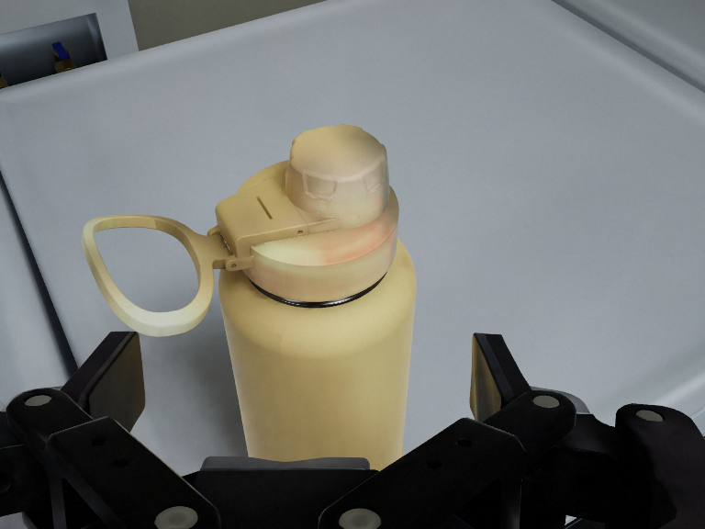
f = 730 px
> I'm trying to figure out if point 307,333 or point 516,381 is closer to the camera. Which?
point 516,381
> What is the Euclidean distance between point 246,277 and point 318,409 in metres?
0.069
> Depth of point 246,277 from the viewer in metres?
0.316
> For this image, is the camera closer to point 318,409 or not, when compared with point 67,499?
no
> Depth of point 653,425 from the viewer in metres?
0.135
